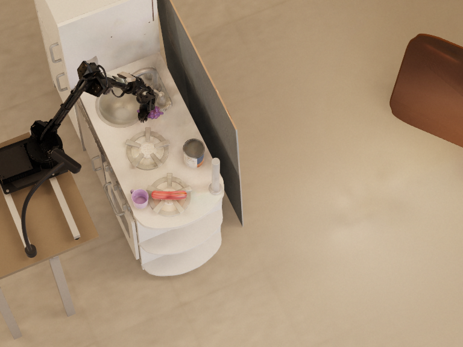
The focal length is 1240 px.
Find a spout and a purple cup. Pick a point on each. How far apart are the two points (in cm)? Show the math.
Spout: at (155, 71), depth ≈ 380.3 cm
Purple cup: at (139, 198), depth ≈ 378.1 cm
Offset in the image plane ≈ 39.1 cm
Depth offset = 380.3 - 378.1 = 2.2 cm
Total distance = √(offset in the image plane² + depth offset²) = √(39.1² + 2.2²) = 39.2 cm
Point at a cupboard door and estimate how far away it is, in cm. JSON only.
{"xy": [84, 123], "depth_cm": 400.8}
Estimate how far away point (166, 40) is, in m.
4.15
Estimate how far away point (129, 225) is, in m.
3.91
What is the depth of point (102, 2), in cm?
362.3
